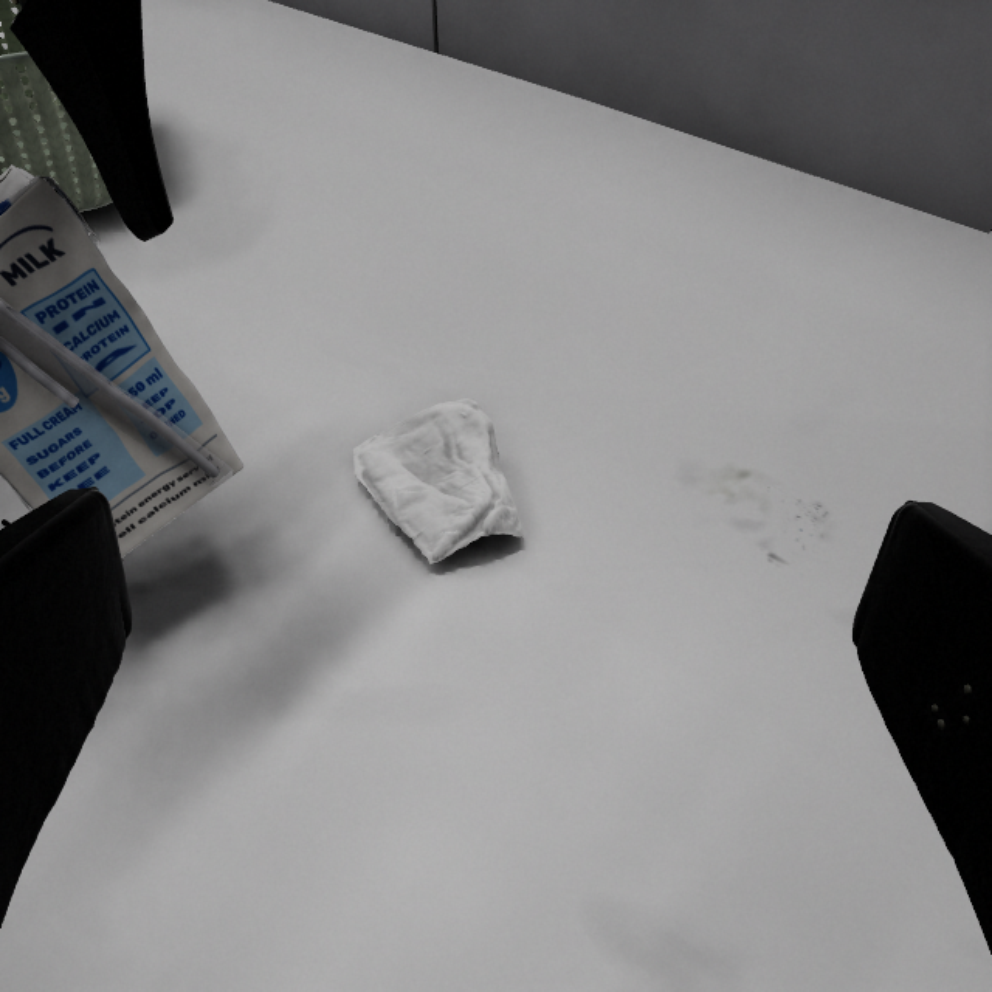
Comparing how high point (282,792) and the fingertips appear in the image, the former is lower.
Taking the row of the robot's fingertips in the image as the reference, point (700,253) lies above it.
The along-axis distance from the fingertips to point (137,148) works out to 173 mm.
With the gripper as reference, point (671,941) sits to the right.
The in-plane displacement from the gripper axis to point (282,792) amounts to 67 mm left and 168 mm down.
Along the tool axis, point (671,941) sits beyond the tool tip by 71 mm.
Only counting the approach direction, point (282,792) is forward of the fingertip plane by 114 mm.
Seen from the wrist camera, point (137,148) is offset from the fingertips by 96 mm left.
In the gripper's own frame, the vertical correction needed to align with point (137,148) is 17 mm up.
